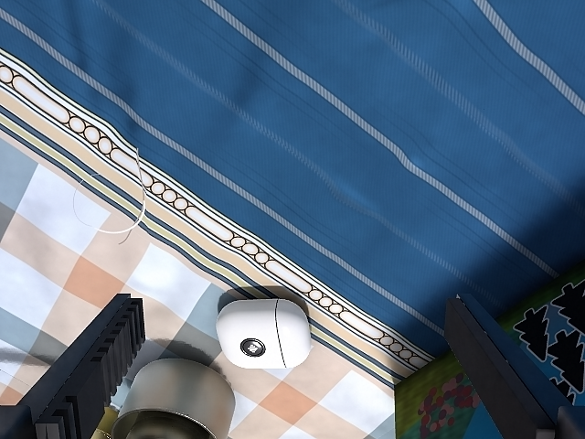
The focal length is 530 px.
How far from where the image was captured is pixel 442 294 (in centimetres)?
30.1

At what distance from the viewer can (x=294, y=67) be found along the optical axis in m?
0.24

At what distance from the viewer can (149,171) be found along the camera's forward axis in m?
0.28

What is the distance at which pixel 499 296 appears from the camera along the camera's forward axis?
29.8 centimetres

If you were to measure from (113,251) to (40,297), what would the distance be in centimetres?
6.8

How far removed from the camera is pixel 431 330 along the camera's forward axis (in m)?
0.32

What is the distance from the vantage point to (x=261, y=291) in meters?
0.32

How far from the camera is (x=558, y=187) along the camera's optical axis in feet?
0.85

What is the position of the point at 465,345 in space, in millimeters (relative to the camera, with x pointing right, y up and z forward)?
(41, -30, 125)

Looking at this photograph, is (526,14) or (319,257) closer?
(526,14)

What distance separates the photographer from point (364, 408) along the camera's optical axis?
359mm

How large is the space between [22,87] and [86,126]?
0.114ft

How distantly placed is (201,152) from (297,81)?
62 mm

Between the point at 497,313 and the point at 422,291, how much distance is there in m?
0.05

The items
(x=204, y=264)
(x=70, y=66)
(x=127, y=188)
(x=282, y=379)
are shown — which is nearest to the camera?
(x=70, y=66)

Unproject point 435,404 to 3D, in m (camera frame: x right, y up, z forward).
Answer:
(0.081, -0.105, 0.304)

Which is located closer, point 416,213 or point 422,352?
point 416,213
